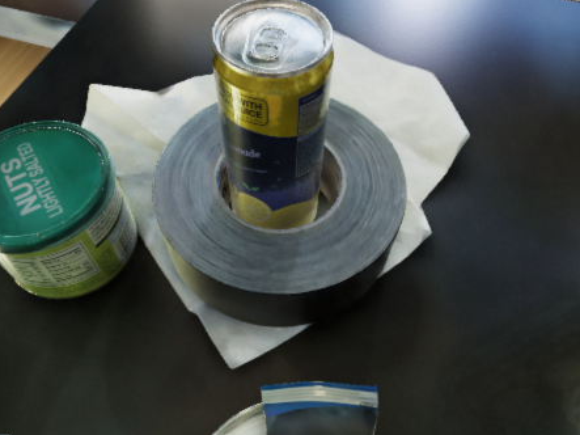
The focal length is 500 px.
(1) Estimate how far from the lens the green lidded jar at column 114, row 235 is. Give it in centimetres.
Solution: around 29.8 centimetres
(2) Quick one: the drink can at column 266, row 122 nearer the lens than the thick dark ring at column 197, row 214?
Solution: yes
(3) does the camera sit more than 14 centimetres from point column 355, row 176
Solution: yes
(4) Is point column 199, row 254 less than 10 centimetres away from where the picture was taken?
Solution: no
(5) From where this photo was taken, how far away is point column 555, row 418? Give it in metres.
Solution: around 0.275 metres
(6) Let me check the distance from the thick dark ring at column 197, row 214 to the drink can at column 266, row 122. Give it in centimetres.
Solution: around 8.2 centimetres
